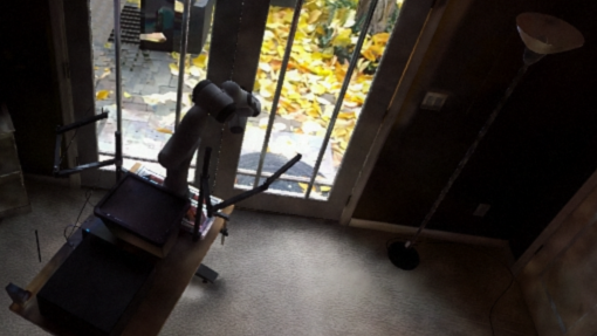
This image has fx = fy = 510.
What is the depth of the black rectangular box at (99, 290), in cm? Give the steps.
True span ≈ 36.7 cm
Opposite edges: (58, 267), (135, 311)
Span in pixels = sqrt((135 - 58)^2 + (311 - 267)^2) = 89 px
Distance = focal length * true span / span in pixels = 510 * 36.7 / 89 = 210.3 cm
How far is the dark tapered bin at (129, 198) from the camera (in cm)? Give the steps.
True span ≈ 36.1 cm
Opposite edges: (108, 190), (177, 225)
Span in pixels = sqrt((177 - 108)^2 + (225 - 190)^2) = 77 px
Distance = focal length * true span / span in pixels = 510 * 36.1 / 77 = 239.1 cm
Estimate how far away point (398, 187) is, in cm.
330.7
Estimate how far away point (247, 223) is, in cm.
349.1
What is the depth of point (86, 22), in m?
2.668
